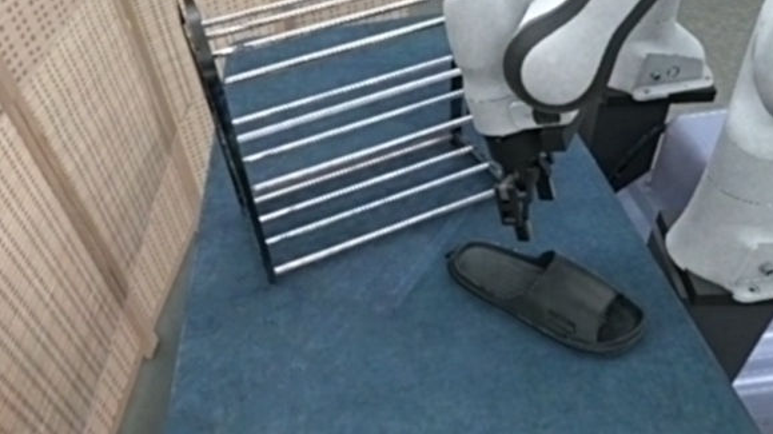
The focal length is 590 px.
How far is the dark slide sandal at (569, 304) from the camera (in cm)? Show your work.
Physical size ≈ 27.2 cm
Edges: (461, 243), (635, 341)
Size in the image = √((635 - 461)² + (341 - 243)²) = 200 px
Distance from the camera = focal length · physical size / size in the image = 590 · 27.2 / 200 = 80.2 cm
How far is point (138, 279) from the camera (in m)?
1.655
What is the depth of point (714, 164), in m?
0.758
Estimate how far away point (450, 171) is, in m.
1.080
